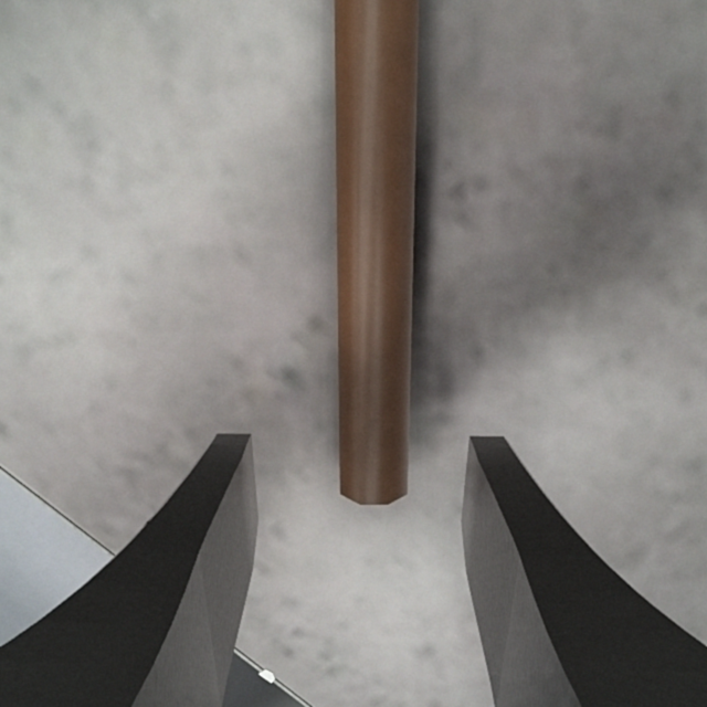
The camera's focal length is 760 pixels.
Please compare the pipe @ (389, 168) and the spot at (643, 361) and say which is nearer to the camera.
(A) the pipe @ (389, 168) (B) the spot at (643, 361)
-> (A) the pipe @ (389, 168)
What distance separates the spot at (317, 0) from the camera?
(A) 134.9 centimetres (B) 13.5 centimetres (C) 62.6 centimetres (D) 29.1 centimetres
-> (B) 13.5 centimetres
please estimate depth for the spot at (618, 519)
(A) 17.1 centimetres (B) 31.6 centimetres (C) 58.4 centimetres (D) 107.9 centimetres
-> (A) 17.1 centimetres
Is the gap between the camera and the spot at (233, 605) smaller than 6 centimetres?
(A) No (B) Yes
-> (A) No
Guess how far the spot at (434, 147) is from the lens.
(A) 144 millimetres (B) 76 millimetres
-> (A) 144 millimetres
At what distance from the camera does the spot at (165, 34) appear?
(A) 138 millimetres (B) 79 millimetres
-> (A) 138 millimetres
